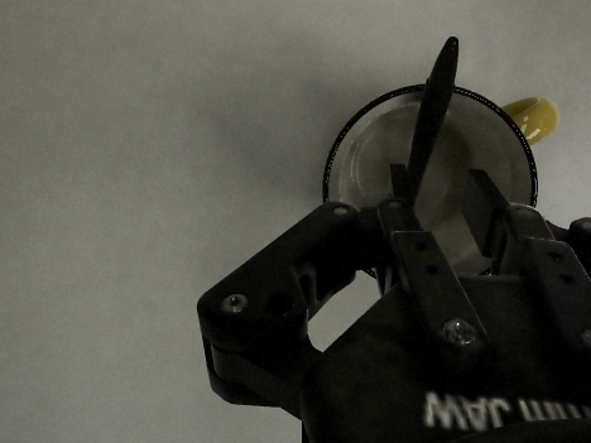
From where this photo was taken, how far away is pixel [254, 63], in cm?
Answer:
About 23.9 centimeters from the camera.
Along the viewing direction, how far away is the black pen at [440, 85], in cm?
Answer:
It's 13.1 centimeters away.
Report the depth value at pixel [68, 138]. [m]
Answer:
It's roughly 0.276 meters from the lens.
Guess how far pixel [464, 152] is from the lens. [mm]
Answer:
219 millimeters.
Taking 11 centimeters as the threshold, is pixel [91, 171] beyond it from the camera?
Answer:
yes
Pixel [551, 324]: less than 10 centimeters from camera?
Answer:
yes
